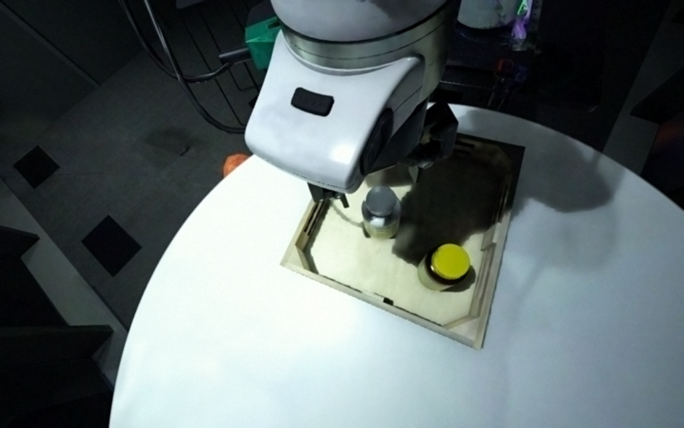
Where along the depth axis is the point at (304, 379), counting from the camera?
(1) 366 mm (2) 233 mm
1
How much distance separates the camera from the point at (371, 201)?
(1) 335 mm (2) 159 mm
1
Can you tell how far the point at (357, 202) is from the camera?
(1) 451 mm (2) 662 mm (3) 209 mm (4) 307 mm
1
Camera distance of the point at (454, 295)?
(1) 372 mm (2) 170 mm
1
Estimate how far the point at (348, 254) lies from the point at (304, 379) in the physical scene.
(1) 90 mm (2) 192 mm (3) 42 mm (4) 20 mm
2
Is the separation between the point at (348, 254) and the camera under 680 mm?
(1) No (2) Yes
2
what depth is the point at (340, 410) at
(1) 685 mm (2) 346 mm
2
